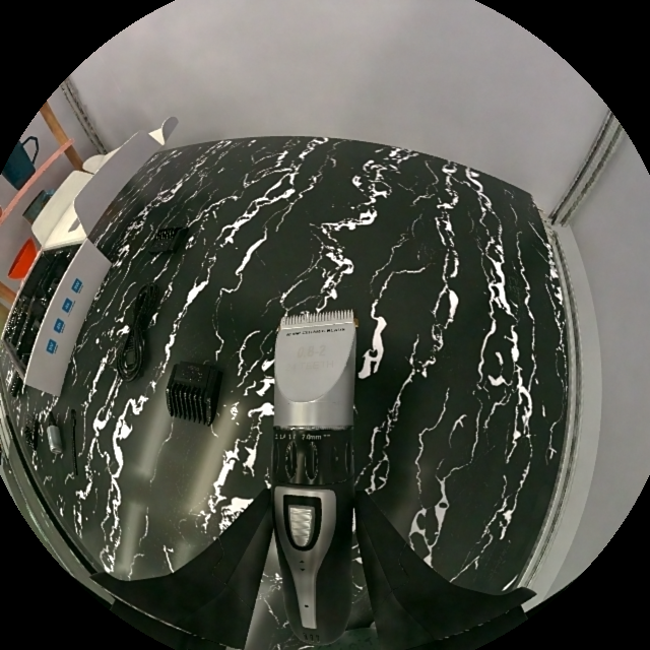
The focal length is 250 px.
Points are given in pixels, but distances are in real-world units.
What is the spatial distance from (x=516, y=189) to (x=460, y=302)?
28.9 cm

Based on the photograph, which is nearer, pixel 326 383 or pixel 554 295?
pixel 326 383

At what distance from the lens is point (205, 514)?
137 mm

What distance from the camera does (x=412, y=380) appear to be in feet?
0.569

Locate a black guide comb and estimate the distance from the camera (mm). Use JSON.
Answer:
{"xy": [191, 403], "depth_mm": 164}

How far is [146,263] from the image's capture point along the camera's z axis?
0.250 m

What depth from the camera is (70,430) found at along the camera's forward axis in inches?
6.41

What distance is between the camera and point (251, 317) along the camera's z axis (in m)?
0.205

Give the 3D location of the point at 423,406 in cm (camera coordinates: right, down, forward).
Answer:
(7.2, 6.0, 16.5)

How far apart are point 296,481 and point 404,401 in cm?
11.5

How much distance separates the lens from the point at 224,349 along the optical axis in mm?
194

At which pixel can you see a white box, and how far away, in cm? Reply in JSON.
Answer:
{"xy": [51, 340], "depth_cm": 16.9}

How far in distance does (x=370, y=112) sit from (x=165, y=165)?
1.441 ft

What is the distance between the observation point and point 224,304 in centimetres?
21.3

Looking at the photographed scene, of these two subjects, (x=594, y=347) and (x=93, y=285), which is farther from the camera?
(x=93, y=285)

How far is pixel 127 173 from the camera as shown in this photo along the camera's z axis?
235 mm

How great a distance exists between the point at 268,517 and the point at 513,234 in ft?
1.168

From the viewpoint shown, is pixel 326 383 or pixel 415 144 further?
pixel 415 144

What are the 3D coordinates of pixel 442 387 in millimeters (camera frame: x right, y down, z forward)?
(89, 48, 169)
